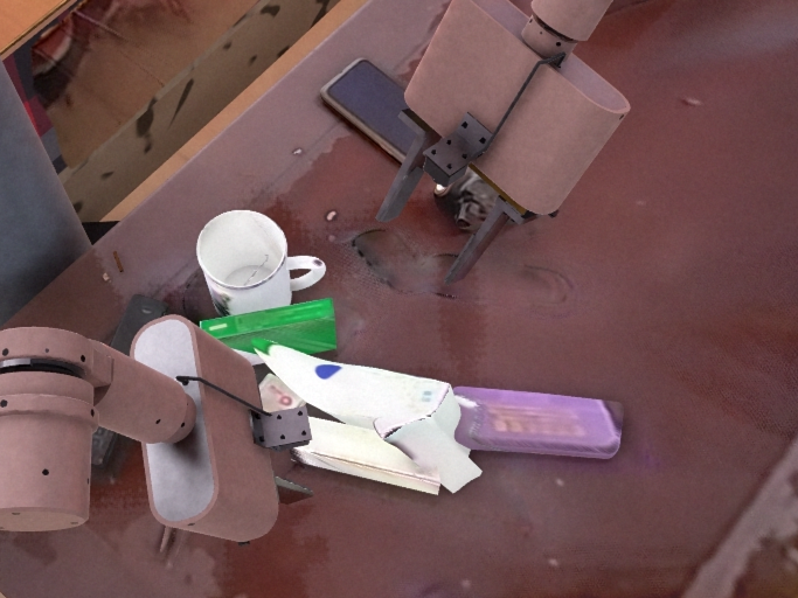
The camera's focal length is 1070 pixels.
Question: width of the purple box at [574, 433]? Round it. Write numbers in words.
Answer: six centimetres

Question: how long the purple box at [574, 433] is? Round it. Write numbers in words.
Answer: sixteen centimetres

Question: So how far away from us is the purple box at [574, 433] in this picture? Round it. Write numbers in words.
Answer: one hundred two centimetres

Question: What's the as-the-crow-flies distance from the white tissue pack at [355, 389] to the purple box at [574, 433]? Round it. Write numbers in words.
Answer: twenty-one centimetres

